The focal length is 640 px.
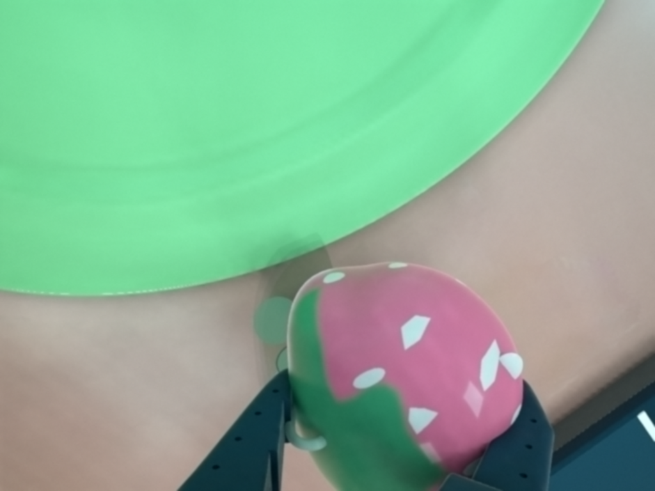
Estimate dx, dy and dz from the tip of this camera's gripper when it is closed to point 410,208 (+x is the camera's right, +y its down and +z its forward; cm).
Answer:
(1.8, -4.7, 2.7)

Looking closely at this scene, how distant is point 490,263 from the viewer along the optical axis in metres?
0.222

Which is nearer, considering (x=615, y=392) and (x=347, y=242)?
(x=347, y=242)

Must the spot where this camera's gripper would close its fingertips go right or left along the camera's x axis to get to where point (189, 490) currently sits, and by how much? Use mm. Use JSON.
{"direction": "left", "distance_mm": 36}

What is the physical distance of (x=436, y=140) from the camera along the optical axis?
0.184 metres

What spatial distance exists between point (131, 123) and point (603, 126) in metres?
0.146

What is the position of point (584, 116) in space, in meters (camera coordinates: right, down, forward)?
(0.082, -0.041, 0.205)

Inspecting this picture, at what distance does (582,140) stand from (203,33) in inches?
4.87

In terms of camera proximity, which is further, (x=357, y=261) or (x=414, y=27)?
(x=357, y=261)

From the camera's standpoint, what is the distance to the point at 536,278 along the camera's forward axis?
0.752 feet

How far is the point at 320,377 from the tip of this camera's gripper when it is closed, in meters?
0.033

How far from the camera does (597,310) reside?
0.242 m

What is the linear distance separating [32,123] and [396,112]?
3.82 inches

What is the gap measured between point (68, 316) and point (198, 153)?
6.6cm

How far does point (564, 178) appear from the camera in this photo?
0.213 m

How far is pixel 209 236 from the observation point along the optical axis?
0.183 m

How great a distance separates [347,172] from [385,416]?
0.073 meters

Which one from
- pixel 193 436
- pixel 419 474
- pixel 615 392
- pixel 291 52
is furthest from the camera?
pixel 615 392

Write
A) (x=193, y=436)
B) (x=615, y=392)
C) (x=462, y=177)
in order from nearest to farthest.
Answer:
1. (x=462, y=177)
2. (x=193, y=436)
3. (x=615, y=392)

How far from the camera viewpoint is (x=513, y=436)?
0.471ft

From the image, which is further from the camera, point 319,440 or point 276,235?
point 276,235

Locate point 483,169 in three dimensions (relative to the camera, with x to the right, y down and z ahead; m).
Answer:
(0.050, -0.024, 0.205)

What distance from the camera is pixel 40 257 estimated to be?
0.174 metres

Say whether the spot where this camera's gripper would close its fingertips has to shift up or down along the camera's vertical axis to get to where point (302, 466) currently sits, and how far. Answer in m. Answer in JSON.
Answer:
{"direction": "down", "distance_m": 0.048}

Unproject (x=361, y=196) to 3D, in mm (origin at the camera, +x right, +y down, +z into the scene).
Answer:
(10, -14, 186)

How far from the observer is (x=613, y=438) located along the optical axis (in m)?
0.247

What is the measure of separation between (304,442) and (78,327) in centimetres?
8.7
